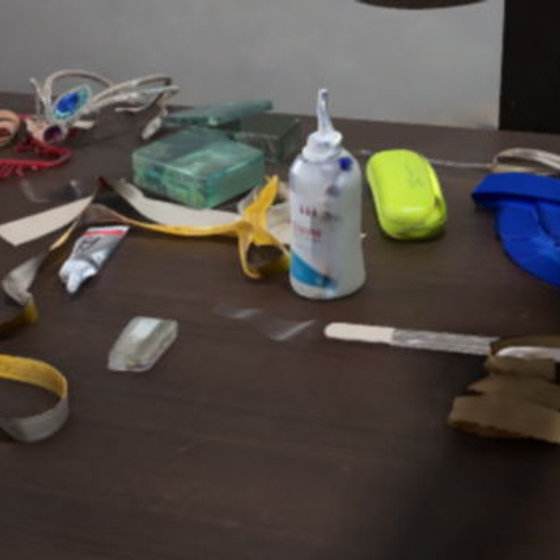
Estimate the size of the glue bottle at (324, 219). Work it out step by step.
Actual size ~ 11.9 cm
Edge pixels: (322, 159), (328, 299)
Size in pixels = sqrt((328 - 322)**2 + (299 - 159)**2) = 140 px
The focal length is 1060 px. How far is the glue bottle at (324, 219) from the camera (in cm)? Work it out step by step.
Distance from the camera = focal length * actual size / size in pixels = 1060 * 11.9 / 140 = 90.1 cm
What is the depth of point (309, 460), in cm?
70.1
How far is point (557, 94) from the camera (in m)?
1.225
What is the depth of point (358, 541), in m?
0.633
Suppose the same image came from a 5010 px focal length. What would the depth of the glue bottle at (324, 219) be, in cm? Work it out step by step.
Distance from the camera = focal length * actual size / size in pixels = 5010 * 11.9 / 140 = 425.9 cm
